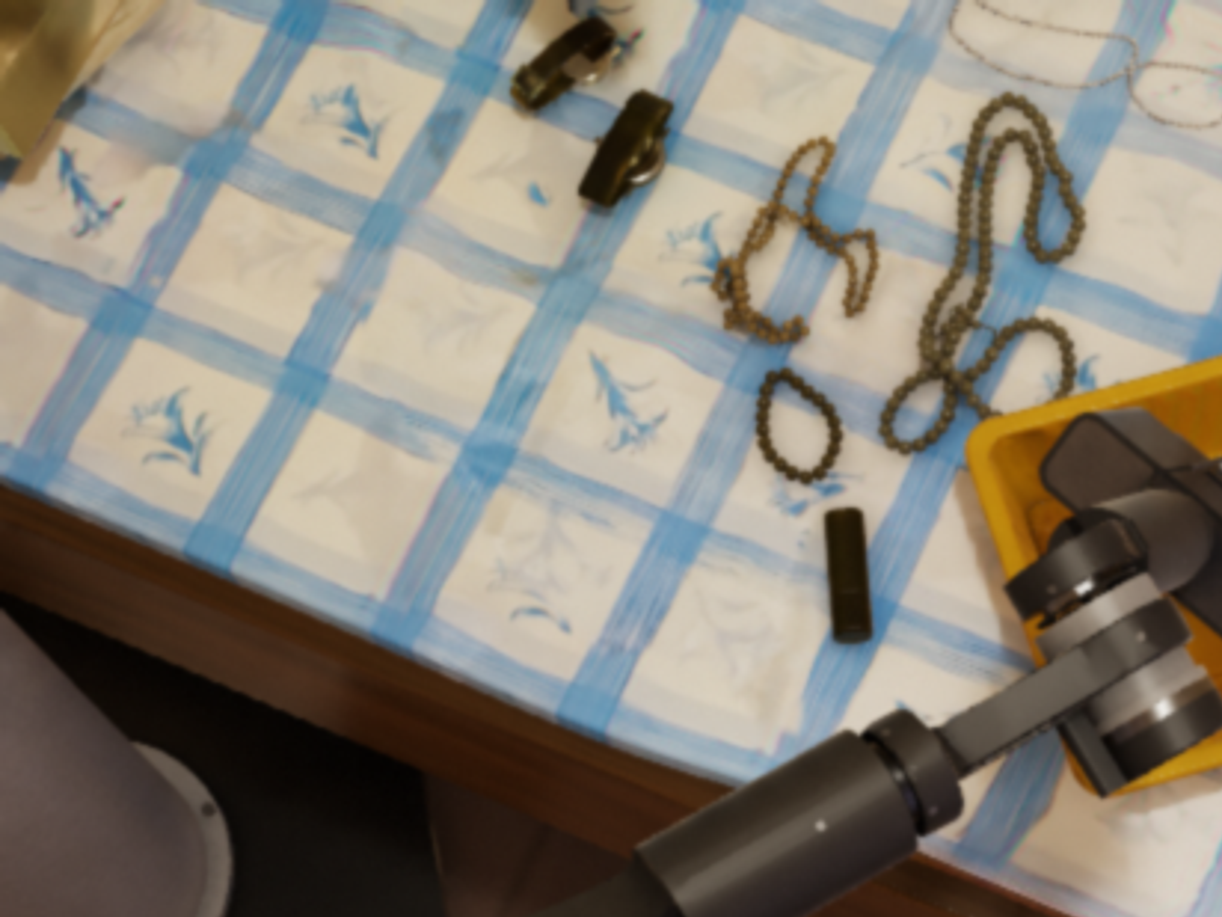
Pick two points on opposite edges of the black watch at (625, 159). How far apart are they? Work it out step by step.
Real size ≈ 7.4 cm
Edge pixels: (606, 207), (653, 95)
Size in the image = √((653 − 606)² + (207 − 95)²) = 121 px
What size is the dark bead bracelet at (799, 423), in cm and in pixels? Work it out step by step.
Real size ≈ 6.1 cm
Edge pixels: (799, 377), (799, 480)
Size in the image = 480 − 377 = 103 px
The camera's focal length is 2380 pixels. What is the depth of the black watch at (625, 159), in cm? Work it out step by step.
Distance = focal length × real size ÷ size in the image = 2380 × 7.4 ÷ 121 = 145.6 cm
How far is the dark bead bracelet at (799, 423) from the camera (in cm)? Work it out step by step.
Distance = focal length × real size ÷ size in the image = 2380 × 6.1 ÷ 103 = 141.0 cm
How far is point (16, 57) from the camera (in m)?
1.322
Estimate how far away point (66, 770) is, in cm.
146.7
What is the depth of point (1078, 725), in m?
1.002
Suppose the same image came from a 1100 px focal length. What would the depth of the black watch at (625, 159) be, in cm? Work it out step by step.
Distance = focal length × real size ÷ size in the image = 1100 × 7.4 ÷ 121 = 67.3 cm
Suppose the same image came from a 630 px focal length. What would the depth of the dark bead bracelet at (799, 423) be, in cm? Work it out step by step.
Distance = focal length × real size ÷ size in the image = 630 × 6.1 ÷ 103 = 37.3 cm
